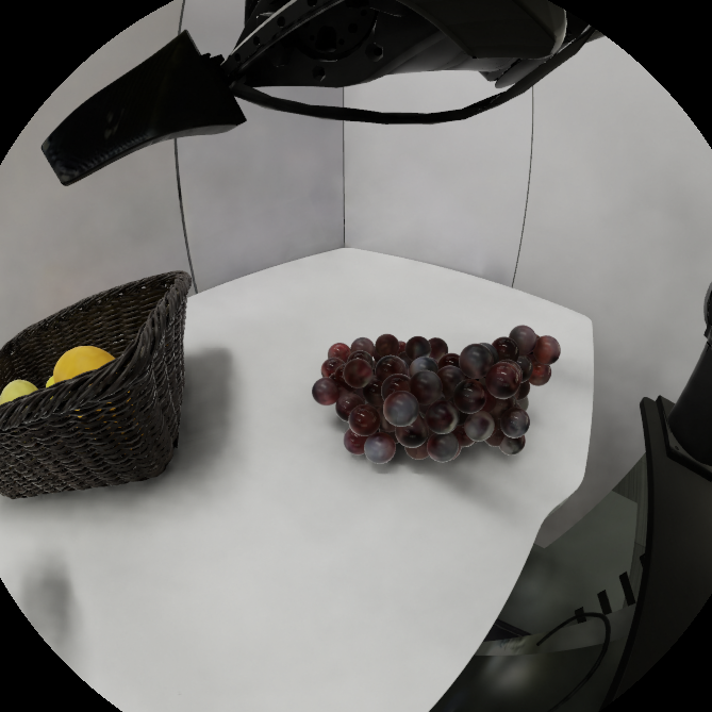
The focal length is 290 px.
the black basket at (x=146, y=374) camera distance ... 4.7 inches
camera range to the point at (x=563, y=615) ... 17.2 inches
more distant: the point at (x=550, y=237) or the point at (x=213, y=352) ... The point at (x=550, y=237)
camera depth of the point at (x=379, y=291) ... 16.8 inches
